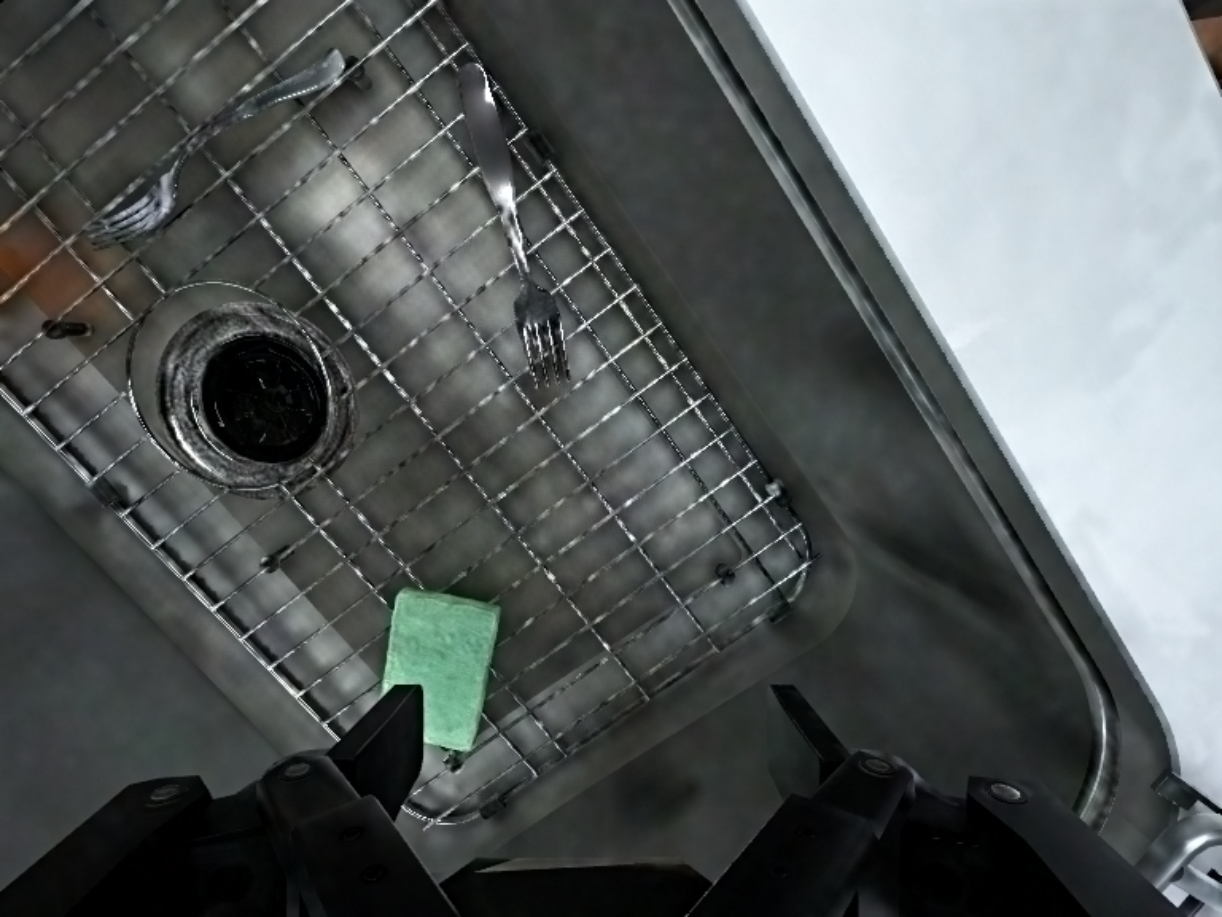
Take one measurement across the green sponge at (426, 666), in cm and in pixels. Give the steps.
Actual span ≈ 6.8 cm
Edge pixels: (386, 659), (488, 679)
Span in the image = √((488 - 386)² + (679 - 659)²) = 104 px
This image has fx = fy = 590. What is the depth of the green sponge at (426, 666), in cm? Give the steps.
Distance = focal length · actual span / span in the image = 590 · 6.8 / 104 = 38.6 cm
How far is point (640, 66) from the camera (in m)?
0.200
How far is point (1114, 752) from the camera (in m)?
0.208
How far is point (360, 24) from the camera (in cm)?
34.4
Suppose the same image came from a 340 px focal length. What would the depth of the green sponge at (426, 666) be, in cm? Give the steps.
Distance = focal length · actual span / span in the image = 340 · 6.8 / 104 = 22.2 cm
